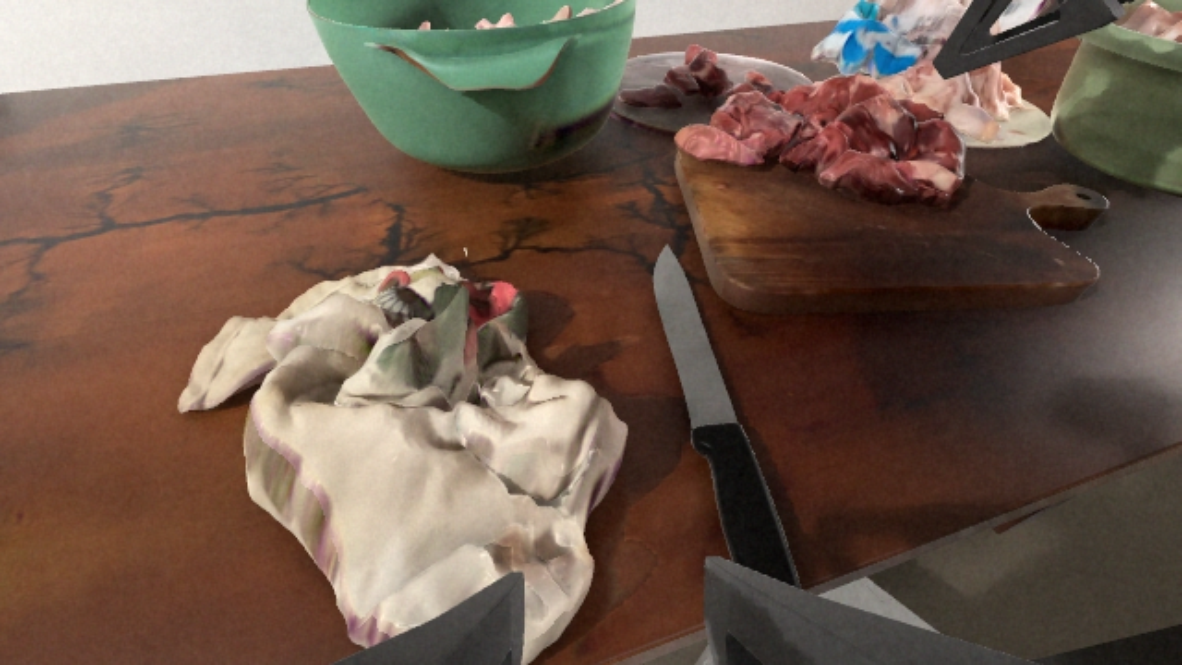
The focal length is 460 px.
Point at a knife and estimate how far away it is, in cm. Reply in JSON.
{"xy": [708, 399], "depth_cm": 25.3}
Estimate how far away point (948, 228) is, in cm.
34.4
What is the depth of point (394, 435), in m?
0.177
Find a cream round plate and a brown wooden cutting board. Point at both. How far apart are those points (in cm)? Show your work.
Cream round plate: pixel (1027, 122), depth ~ 51.6 cm
Brown wooden cutting board: pixel (957, 252), depth ~ 32.3 cm
Offset in the image plane ~ 29.5 cm
Depth offset = 51.6 - 32.3 = 19.3 cm
Distance = sqrt(offset in the image plane**2 + depth offset**2) = sqrt(29.5**2 + 19.3**2) = 35.3 cm
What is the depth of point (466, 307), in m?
0.205
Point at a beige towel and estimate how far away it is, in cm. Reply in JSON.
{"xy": [361, 444], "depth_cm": 18.1}
